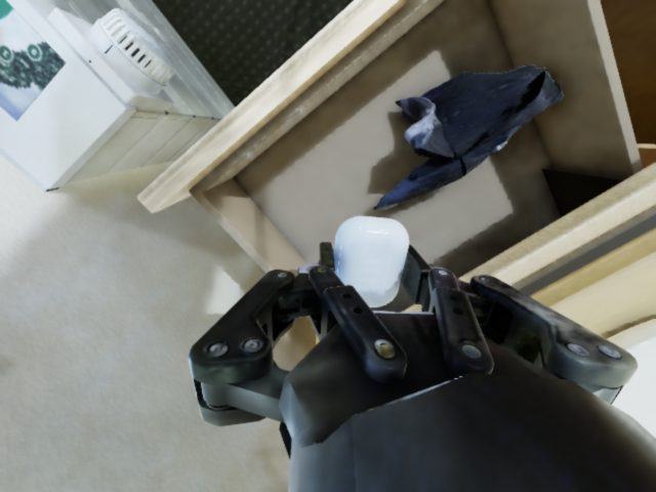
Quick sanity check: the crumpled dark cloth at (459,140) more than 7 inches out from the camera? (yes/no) yes
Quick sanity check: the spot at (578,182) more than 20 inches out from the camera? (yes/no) no
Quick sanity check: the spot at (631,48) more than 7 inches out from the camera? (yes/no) yes
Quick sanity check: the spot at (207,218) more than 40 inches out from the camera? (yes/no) no
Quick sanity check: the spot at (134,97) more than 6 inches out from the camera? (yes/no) yes
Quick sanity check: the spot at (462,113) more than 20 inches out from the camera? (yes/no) no
